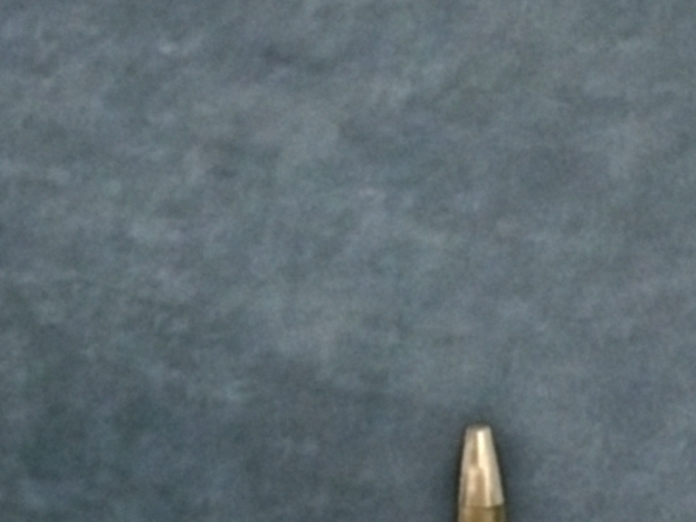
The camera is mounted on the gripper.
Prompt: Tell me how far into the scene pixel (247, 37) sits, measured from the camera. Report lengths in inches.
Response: 10.4 in

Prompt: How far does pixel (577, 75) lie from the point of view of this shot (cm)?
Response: 25.9 cm

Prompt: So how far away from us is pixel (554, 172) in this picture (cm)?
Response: 26.1 cm

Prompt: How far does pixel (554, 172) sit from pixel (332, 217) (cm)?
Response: 4.3 cm

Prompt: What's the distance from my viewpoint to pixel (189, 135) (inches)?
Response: 10.5 in

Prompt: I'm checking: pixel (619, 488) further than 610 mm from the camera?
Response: no

